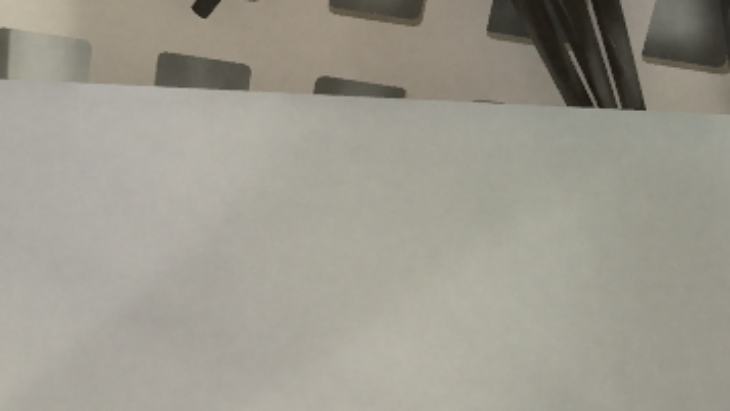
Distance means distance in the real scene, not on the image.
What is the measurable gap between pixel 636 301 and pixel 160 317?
0.03 m

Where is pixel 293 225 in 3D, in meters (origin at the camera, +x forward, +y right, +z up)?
(0.104, -0.005, -0.001)

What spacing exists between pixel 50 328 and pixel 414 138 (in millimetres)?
30

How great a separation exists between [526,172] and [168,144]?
24mm

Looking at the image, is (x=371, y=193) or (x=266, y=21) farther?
(x=266, y=21)

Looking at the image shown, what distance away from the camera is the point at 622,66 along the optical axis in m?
0.13

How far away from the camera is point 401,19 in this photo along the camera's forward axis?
0.13 m

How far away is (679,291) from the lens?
0.349ft

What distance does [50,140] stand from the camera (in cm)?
10.1

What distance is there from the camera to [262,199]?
103 mm

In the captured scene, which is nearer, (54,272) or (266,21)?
(54,272)

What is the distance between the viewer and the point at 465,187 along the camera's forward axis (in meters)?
0.10

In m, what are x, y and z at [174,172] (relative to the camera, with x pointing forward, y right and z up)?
(0.102, -0.013, 0.002)

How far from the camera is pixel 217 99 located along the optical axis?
0.10 m

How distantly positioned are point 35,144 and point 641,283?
0.04 metres

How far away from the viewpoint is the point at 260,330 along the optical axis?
0.351ft

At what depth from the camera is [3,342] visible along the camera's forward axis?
0.11 metres

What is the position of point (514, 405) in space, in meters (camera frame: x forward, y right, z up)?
(0.110, 0.011, -0.015)
